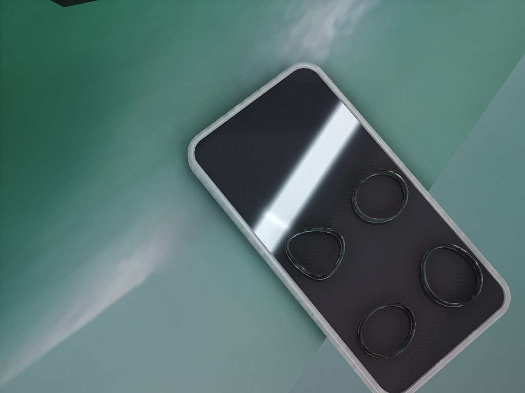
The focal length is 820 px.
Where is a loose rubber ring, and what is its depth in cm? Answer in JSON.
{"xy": [336, 234], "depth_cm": 38.9}
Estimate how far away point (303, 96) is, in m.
0.41
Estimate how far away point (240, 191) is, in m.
0.40
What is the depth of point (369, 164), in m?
0.40
